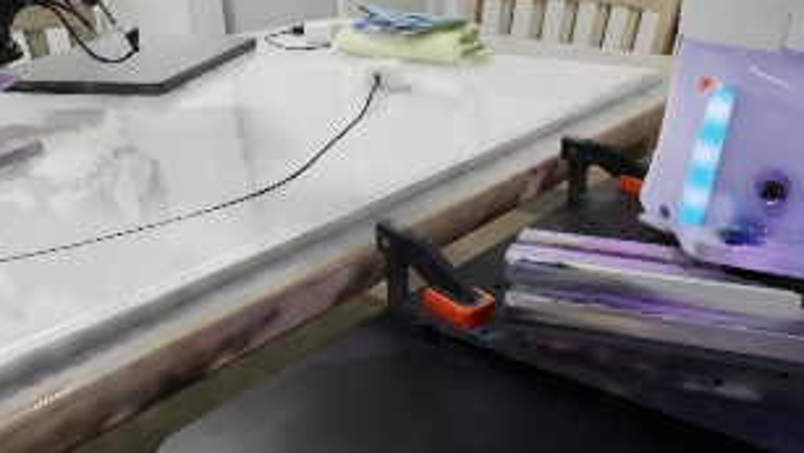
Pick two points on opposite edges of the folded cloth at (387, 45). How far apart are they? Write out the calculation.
Real span ≈ 20.8 cm
Edge pixels: (330, 45), (476, 45)
Span in pixels = 476 − 330 = 146 px
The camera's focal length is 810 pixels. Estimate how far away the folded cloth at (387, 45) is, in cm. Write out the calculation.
Distance = focal length × real span ÷ span in pixels = 810 × 20.8 ÷ 146 = 115.4 cm
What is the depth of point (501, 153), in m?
0.716
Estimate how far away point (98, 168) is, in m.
0.669
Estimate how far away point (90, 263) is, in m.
0.494
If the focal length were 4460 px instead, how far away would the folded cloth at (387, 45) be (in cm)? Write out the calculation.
Distance = focal length × real span ÷ span in pixels = 4460 × 20.8 ÷ 146 = 635.4 cm
